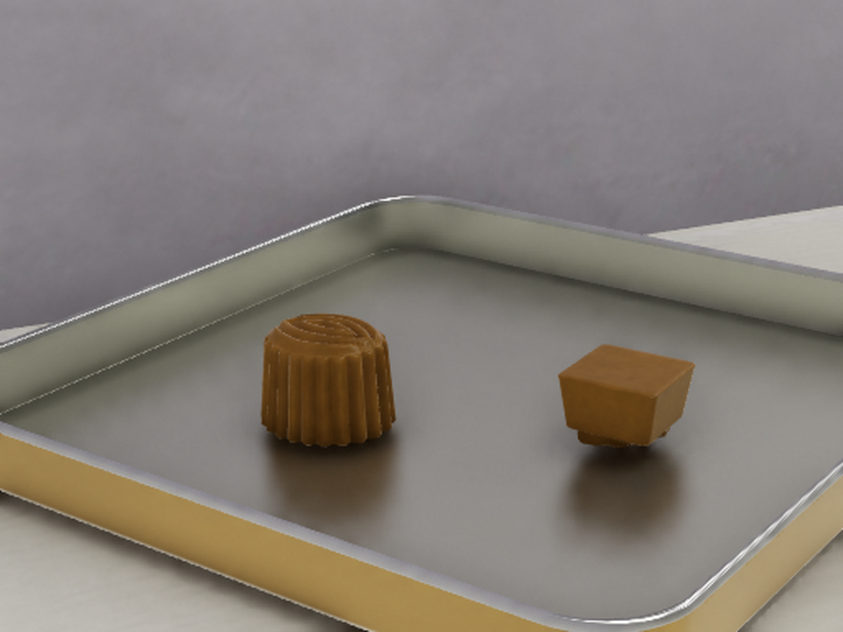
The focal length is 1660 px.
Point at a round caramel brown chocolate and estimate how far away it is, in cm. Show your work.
Position in the image: (328, 382)
Opposite edges: (328, 314), (328, 446)
Apparent span = 446 - 314 = 132 px
Actual span ≈ 2.9 cm
Distance = focal length × actual span / apparent span = 1660 × 2.9 / 132 = 36.5 cm
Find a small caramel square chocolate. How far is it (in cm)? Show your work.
Position in the image: (633, 412)
Opposite edges: (559, 386), (683, 412)
Apparent span = √((683 - 559)² + (412 - 386)²) = 127 px
Actual span ≈ 2.8 cm
Distance = focal length × actual span / apparent span = 1660 × 2.8 / 127 = 36.6 cm
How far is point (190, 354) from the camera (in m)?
0.404
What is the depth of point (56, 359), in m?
0.385
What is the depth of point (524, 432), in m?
0.359
